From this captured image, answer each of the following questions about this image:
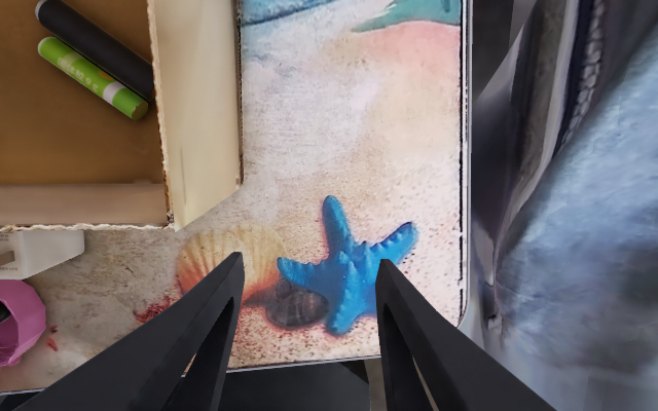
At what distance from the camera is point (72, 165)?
21.7cm

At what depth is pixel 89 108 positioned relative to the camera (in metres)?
0.211

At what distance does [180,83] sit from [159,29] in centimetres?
2.1

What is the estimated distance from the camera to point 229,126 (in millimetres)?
201

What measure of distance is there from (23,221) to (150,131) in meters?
0.106

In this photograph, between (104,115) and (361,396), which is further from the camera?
(361,396)

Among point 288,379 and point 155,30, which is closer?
point 155,30

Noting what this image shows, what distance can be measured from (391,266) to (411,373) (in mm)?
32

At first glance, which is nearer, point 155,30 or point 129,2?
point 155,30

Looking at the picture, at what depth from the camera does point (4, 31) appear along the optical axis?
200 mm

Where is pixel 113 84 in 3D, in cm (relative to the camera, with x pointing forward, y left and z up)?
(19.7, 13.8, 7.8)

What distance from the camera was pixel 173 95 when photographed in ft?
0.400

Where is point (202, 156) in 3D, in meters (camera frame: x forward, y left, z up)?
(0.152, 0.063, 0.024)

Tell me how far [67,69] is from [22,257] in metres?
0.118

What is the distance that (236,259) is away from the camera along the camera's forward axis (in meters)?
0.100

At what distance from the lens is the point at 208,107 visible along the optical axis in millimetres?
161

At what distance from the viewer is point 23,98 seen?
20.8 cm
